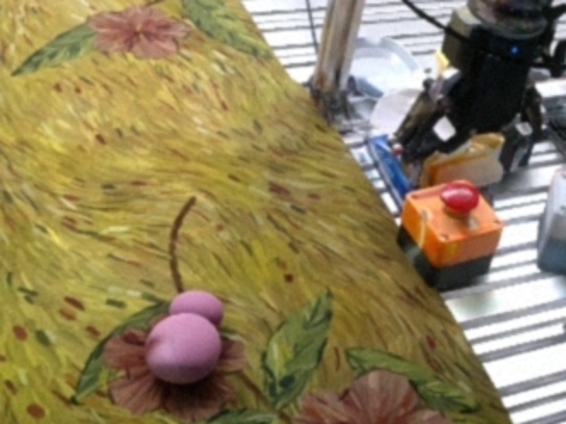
[request] Estimate the orange-topped button box located at (444,230)'s real width, not how big it looks in the image. (Unit: cm) Answer in JSON.
[reply] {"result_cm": 10.7}
